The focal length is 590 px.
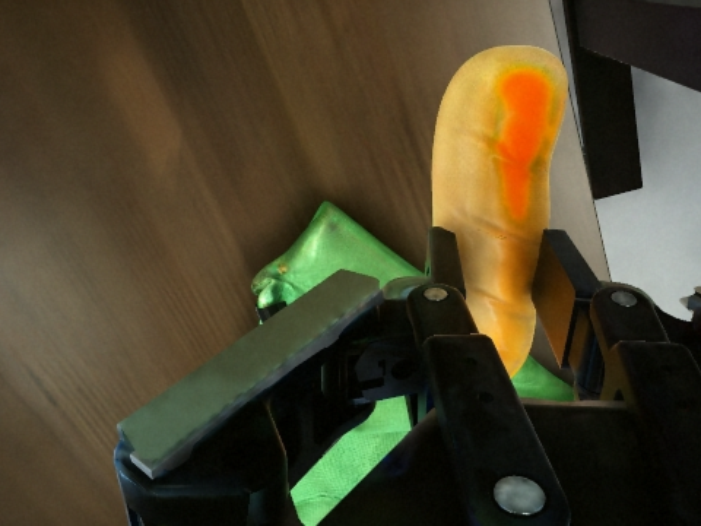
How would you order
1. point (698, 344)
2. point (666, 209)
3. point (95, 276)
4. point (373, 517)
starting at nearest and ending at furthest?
point (373, 517) < point (698, 344) < point (95, 276) < point (666, 209)

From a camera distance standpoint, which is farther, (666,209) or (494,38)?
(666,209)

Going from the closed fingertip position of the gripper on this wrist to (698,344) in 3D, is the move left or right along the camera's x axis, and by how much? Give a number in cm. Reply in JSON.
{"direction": "right", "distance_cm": 2.9}

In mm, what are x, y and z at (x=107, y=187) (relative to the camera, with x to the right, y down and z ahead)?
(-103, -32, 254)

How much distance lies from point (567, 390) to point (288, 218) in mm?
154

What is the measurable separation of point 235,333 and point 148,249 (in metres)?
0.06

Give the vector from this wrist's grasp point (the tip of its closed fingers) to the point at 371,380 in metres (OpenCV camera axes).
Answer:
(-0.036, 0.025, -0.046)

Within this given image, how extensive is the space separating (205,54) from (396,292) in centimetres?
14.3

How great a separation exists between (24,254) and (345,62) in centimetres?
16.8

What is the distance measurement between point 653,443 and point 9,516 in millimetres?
378

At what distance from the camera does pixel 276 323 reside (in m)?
0.10

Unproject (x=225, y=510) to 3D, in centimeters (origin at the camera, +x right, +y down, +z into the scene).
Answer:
(-1.7, 3.3, 7.9)

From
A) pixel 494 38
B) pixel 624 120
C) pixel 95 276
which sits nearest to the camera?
pixel 494 38

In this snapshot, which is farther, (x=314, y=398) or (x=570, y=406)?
(x=314, y=398)

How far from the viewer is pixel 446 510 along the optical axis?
77 mm

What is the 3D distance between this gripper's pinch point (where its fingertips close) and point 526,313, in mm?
20

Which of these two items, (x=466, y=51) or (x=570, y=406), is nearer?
(x=570, y=406)

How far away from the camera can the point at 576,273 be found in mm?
137

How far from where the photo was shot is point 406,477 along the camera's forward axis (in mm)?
82

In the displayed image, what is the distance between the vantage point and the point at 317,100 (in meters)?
0.23

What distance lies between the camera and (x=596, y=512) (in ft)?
0.25

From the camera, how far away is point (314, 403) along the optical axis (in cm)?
12.6

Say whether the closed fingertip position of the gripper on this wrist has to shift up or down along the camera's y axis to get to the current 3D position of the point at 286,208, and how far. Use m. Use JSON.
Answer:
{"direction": "up", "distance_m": 0.023}

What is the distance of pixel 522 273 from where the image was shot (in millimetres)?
162

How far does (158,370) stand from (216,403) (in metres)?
0.22

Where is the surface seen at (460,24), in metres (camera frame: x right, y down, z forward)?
(0.041, -0.089, 0.218)

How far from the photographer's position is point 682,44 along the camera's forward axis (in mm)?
535
